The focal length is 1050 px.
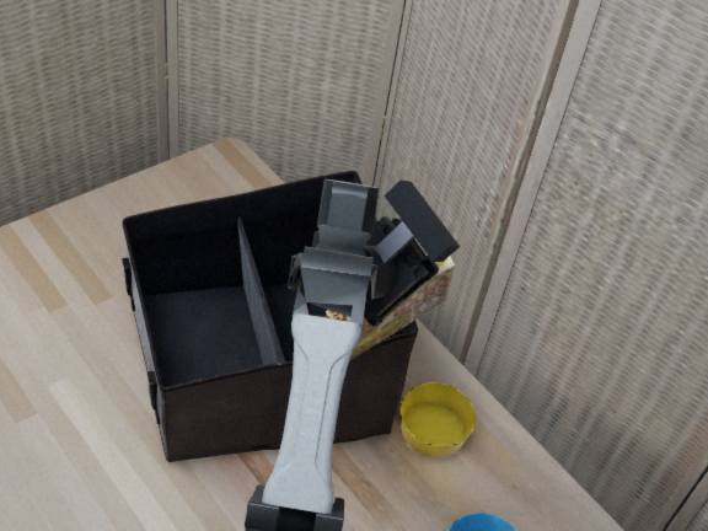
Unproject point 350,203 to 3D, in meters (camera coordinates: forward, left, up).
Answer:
(1.029, 0.003, 0.061)

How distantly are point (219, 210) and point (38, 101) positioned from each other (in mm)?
425

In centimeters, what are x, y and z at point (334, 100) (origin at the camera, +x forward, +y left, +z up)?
(190.0, 3.4, 29.9)

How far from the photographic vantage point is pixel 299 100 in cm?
192.0

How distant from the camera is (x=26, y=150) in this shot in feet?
6.066

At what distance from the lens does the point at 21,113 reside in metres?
1.788

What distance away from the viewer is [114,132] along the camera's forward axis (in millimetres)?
1961

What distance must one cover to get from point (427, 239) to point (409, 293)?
9.4 centimetres

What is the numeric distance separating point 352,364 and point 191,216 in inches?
14.64

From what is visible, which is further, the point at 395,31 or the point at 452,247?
the point at 395,31

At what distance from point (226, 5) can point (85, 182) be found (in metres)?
0.452

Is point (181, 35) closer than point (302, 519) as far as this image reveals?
No

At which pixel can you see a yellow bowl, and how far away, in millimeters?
(427, 416), 1633 millimeters

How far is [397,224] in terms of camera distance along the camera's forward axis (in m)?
1.153

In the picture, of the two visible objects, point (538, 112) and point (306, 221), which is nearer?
point (538, 112)

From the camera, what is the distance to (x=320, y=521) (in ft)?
3.168

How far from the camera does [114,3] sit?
1765 mm

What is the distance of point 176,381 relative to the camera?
1611 mm
